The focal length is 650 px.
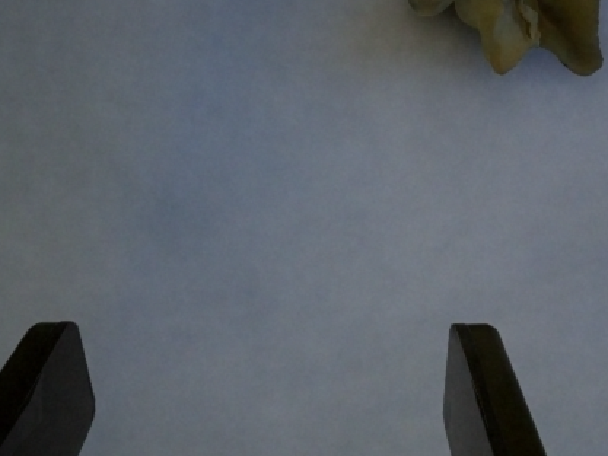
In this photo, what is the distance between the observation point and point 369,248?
22.9 cm

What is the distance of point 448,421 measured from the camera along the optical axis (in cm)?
11.4

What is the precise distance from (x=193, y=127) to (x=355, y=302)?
85 millimetres

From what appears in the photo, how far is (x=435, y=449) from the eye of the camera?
0.877 ft

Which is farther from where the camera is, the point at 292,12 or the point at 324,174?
the point at 324,174

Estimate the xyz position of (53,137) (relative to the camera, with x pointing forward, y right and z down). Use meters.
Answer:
(0.202, -0.077, -0.028)

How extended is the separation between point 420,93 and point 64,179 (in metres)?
0.117

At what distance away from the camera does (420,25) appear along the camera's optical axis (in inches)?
7.92

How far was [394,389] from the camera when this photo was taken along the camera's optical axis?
0.254 m

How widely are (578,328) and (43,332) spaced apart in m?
0.210

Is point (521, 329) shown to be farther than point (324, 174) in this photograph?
Yes

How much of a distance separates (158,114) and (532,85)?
123 millimetres

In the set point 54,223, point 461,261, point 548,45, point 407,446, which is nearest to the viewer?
point 548,45

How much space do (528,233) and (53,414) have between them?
0.180m

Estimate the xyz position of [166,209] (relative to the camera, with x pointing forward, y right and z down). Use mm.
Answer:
(215, -45, -6)

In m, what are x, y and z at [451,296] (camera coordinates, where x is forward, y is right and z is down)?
(0.241, 0.055, 0.025)

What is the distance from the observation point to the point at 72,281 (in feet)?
0.724

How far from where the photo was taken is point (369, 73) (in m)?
0.205

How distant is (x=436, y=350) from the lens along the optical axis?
0.817 ft

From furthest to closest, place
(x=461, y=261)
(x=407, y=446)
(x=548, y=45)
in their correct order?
(x=407, y=446) → (x=461, y=261) → (x=548, y=45)

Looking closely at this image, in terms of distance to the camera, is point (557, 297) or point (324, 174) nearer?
point (324, 174)

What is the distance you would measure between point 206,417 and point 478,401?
174 millimetres

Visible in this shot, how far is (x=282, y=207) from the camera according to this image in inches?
8.64
